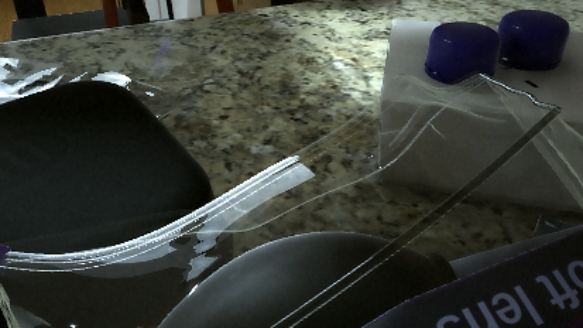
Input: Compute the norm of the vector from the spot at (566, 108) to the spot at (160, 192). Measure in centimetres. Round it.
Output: Just about 17 cm.
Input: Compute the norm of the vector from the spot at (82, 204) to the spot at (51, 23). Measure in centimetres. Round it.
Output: Just about 152 cm.
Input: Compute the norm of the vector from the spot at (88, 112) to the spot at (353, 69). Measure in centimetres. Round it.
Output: Just about 22 cm.
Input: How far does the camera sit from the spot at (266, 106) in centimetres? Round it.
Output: Looks like 34 cm.
